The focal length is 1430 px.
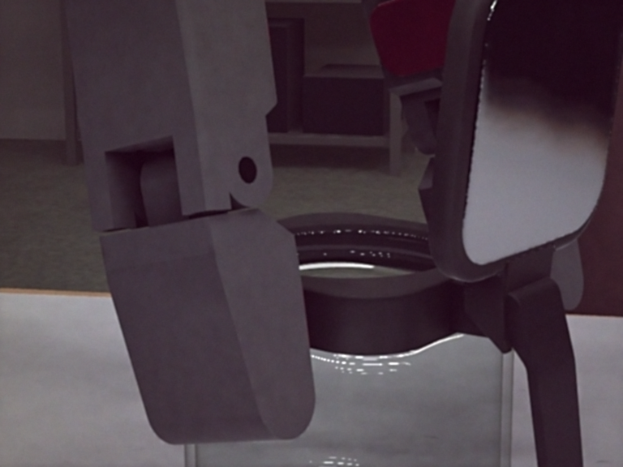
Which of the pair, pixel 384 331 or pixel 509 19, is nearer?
pixel 509 19

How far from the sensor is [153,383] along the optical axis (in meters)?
0.317

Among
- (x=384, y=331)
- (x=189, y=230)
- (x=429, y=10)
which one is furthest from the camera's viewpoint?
(x=429, y=10)

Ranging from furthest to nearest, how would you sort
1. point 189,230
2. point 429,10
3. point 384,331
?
point 429,10 > point 384,331 > point 189,230

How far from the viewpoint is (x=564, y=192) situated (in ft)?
1.112

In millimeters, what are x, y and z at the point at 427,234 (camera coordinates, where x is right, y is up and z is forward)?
(31, 0, 385)

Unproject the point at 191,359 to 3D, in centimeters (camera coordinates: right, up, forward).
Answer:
(-2.6, -2.7, 30.8)

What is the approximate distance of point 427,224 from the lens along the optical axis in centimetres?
39.3

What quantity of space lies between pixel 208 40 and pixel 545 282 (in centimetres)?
10.1

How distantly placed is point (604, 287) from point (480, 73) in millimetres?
414

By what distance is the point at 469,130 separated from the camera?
0.298 m

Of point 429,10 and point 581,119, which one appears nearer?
point 581,119

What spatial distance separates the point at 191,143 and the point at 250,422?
0.060 m

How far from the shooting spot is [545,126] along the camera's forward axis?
324mm

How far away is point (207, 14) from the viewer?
0.986 feet

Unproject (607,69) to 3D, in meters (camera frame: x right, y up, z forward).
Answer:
(0.071, 0.039, 0.341)

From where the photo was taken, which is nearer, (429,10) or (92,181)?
(92,181)

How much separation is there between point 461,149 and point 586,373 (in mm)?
239

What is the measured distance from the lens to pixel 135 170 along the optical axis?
319mm

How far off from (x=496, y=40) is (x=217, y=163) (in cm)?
6.3

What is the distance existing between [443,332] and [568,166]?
4.9cm

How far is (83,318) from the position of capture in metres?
0.587

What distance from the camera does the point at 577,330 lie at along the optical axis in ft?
1.862
